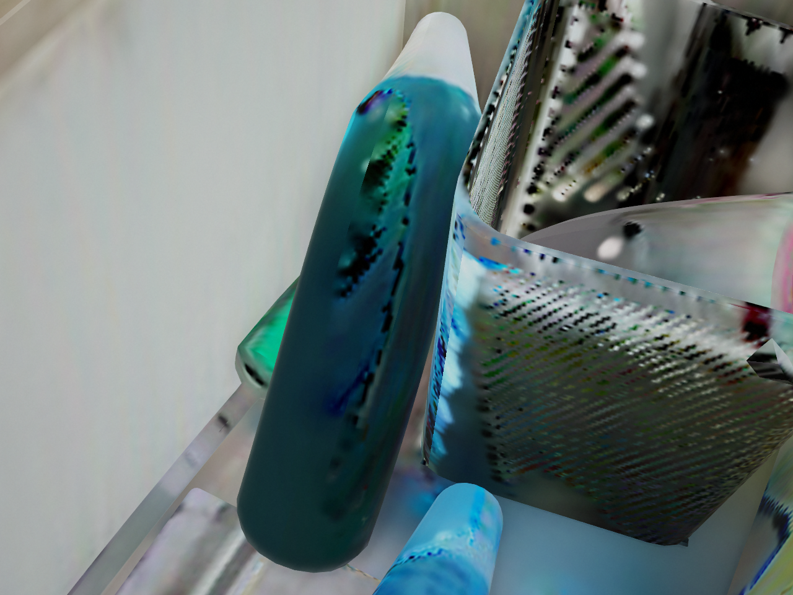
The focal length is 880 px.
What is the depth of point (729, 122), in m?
0.199
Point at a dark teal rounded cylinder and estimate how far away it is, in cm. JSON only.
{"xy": [328, 475], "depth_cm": 19.4}
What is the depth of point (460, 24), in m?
0.225
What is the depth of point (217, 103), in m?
0.164
